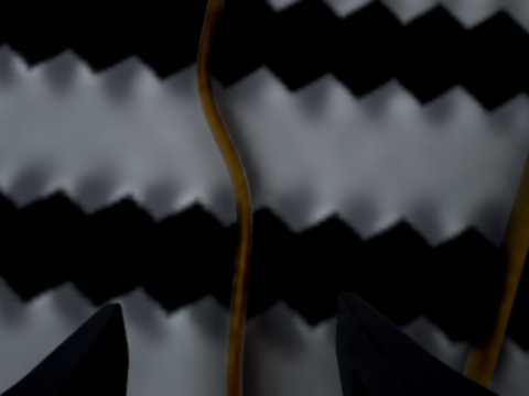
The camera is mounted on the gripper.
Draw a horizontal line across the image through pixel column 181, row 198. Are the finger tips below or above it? below
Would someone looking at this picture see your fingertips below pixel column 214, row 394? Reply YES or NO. NO
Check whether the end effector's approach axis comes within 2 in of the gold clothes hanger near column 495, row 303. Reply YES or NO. NO
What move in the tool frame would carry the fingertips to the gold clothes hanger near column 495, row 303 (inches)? 2.6 in right; 0.6 in down; 0.9 in forward
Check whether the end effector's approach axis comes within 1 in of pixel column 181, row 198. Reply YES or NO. YES
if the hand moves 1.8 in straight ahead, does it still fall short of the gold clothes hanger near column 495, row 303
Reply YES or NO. NO
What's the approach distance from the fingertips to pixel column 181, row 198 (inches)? approx. 2.0 in
